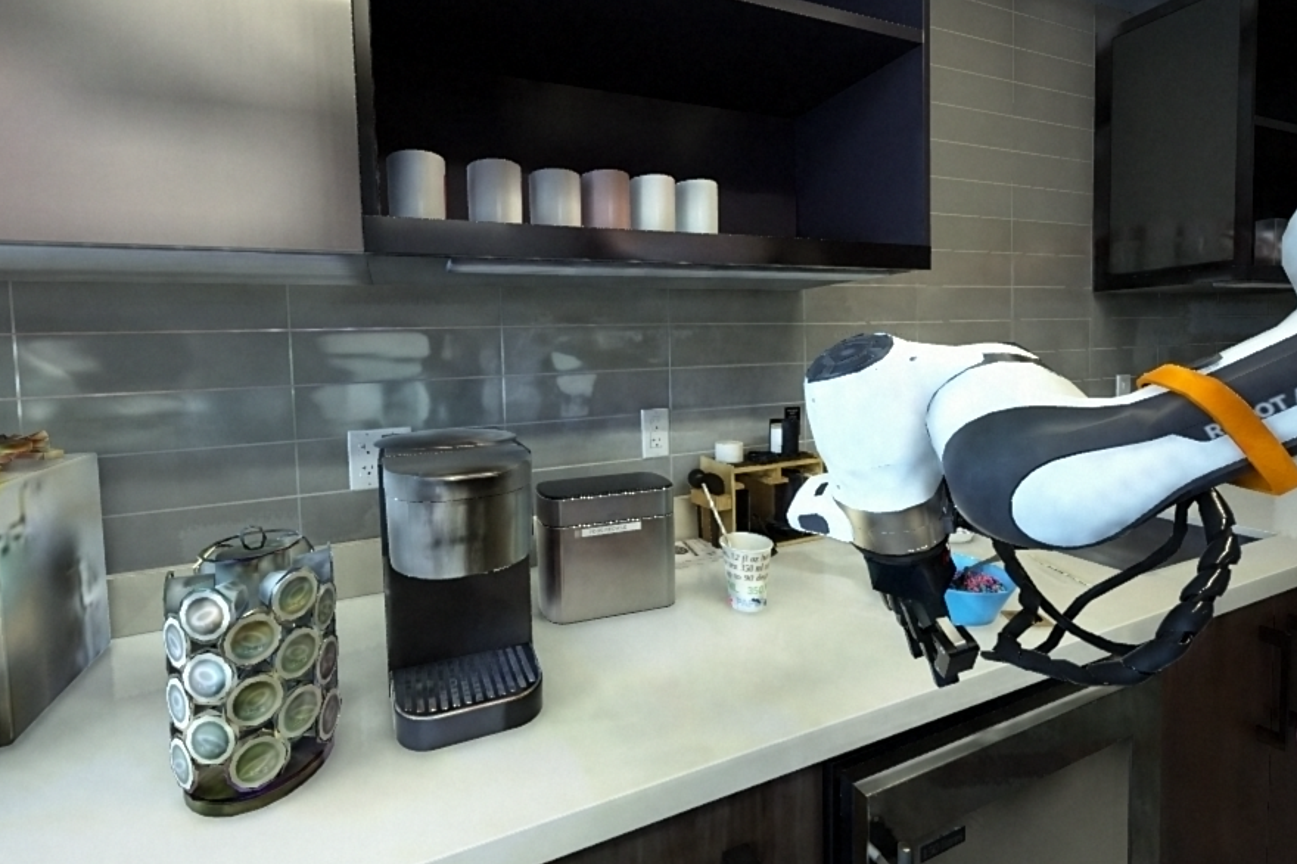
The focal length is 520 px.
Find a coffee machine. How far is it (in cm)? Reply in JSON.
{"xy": [487, 531], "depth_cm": 60.1}
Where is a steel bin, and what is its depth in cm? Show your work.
Pixel: (596, 563)
Edges: (603, 474), (608, 617)
Span in the image = √((608 − 603)² + (617 − 474)²) = 143 px
Physical span ≈ 24.0 cm
Depth = focal length × physical span / span in the image = 520 × 24.0 / 143 = 87.3 cm
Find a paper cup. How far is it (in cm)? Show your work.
Pixel: (747, 565)
Edges: (746, 532), (746, 611)
Span in the image = 611 − 532 = 79 px
Physical span ≈ 13.4 cm
Depth = focal length × physical span / span in the image = 520 × 13.4 / 79 = 88.2 cm
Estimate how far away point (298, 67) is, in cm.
63.4
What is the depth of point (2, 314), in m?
0.825
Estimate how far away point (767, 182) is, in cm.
127.5
